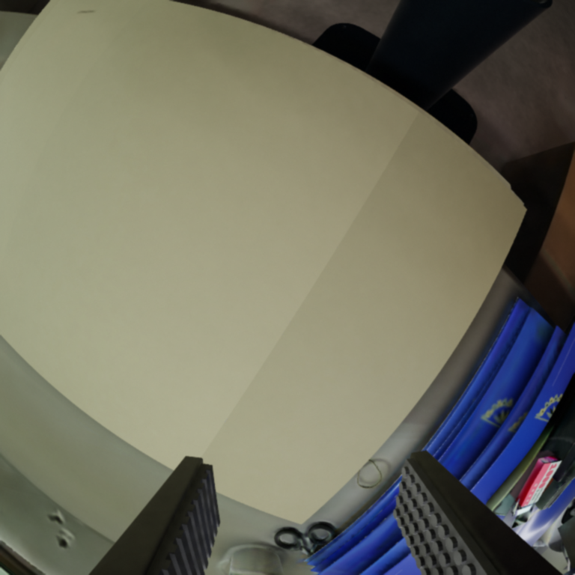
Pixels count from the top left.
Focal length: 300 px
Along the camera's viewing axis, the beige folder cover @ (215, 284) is 22cm out.
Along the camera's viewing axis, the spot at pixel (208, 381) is 23cm out.
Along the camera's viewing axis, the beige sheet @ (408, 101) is 20cm out.
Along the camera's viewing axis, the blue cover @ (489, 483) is 19cm out.
